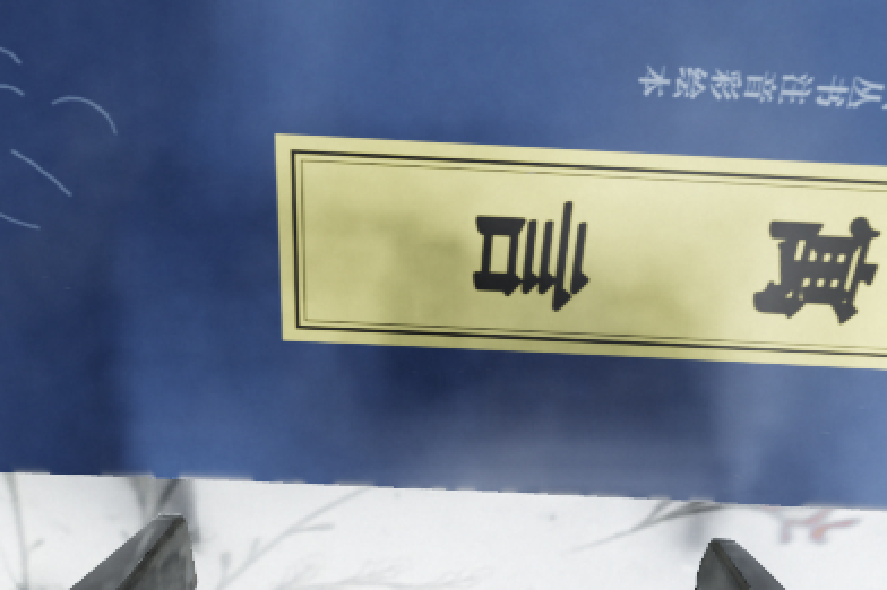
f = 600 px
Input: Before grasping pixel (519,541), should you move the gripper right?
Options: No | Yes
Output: Yes
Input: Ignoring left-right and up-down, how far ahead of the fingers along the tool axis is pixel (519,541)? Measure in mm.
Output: 6 mm
